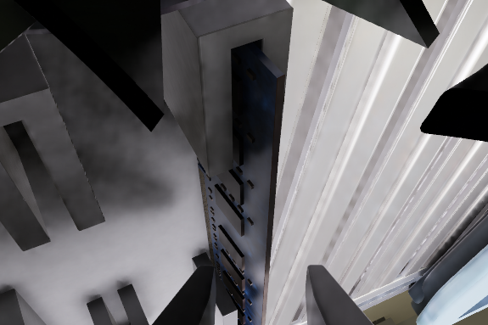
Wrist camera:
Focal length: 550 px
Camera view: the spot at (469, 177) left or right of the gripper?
For alignment with the spot at (469, 177), the direction of travel is right.
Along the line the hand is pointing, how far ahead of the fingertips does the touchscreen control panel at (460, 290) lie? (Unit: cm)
The touchscreen control panel at (460, 290) lies ahead of the gripper tips, along the gripper axis, by 12.2 cm.
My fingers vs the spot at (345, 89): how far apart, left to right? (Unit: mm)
Measured left/right from the fingertips, the spot at (345, 89) sits 25 mm to the right.
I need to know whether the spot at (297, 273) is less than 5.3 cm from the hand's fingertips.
no
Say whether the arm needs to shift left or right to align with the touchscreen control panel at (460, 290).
To grasp the touchscreen control panel at (460, 290), the jaws have to slide right.
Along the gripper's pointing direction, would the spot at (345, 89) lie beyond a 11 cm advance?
no
